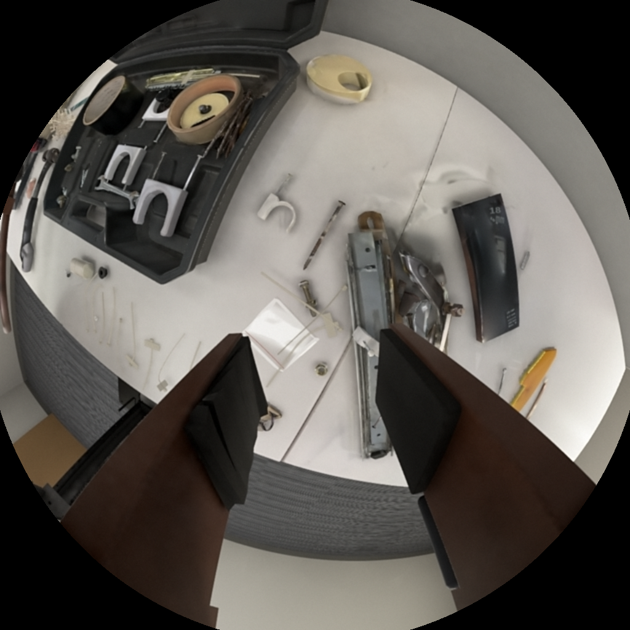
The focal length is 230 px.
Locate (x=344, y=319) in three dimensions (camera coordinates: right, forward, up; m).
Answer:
(0.029, 0.225, -0.005)

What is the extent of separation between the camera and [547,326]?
228 millimetres

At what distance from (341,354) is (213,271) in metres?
0.16

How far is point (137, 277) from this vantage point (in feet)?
0.70

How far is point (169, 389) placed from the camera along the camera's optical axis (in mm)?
249

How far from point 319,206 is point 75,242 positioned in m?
0.38

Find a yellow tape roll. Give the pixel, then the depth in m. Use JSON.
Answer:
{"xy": [325, 80], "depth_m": 0.144}

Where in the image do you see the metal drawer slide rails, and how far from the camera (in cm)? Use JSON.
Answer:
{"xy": [360, 247], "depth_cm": 19.3}

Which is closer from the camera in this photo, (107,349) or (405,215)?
(405,215)

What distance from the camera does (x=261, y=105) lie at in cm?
13.1

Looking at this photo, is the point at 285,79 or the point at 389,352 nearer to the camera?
the point at 389,352

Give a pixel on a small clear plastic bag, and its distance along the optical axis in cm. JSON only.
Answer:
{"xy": [272, 337], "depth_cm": 22.7}

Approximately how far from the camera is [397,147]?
0.597ft

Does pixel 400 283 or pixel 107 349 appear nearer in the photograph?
pixel 400 283

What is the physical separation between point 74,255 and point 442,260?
0.52 m

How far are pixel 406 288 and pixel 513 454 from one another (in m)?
0.22

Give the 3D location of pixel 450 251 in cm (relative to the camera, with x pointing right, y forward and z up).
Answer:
(14.7, 20.9, 6.9)

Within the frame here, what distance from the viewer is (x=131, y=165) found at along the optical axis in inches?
6.47

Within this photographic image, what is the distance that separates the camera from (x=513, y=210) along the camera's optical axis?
19.2 cm

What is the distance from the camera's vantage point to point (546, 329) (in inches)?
9.01

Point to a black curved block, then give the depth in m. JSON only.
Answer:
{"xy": [493, 244], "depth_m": 0.191}
